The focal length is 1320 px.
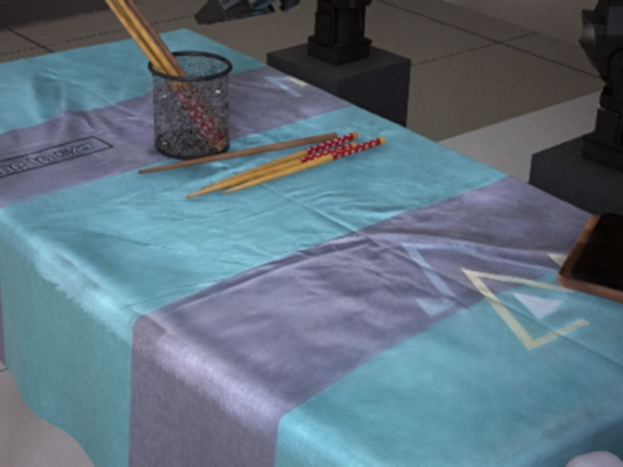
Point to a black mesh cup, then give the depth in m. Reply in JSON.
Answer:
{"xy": [181, 148], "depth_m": 1.455}

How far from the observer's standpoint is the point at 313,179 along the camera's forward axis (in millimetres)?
1428

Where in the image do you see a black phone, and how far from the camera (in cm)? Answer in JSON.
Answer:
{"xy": [614, 262], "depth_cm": 123.6}

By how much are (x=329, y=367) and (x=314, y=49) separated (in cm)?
80.4

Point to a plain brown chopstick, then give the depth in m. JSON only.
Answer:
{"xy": [313, 139], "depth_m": 1.514}

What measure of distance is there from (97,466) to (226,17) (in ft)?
1.600

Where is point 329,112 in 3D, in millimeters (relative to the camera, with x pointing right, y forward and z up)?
(21, 1615, 148)

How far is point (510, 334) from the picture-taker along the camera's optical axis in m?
1.146

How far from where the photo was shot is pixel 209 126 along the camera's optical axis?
57.08 inches

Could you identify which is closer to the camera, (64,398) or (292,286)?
(292,286)

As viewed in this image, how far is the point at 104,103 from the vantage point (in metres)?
1.613

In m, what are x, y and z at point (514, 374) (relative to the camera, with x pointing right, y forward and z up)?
(0.166, 1.086, -0.115)

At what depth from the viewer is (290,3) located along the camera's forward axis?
147.1 centimetres

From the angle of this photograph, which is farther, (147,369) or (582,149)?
(582,149)

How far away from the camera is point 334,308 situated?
3.854ft

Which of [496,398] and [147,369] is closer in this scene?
[496,398]

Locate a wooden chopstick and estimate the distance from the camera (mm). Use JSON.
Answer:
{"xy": [162, 59], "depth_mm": 1439}

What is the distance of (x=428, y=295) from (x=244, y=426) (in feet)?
0.787

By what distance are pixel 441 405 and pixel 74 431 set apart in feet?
1.385

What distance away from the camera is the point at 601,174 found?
147.4 centimetres

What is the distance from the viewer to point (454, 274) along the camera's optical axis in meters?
1.240
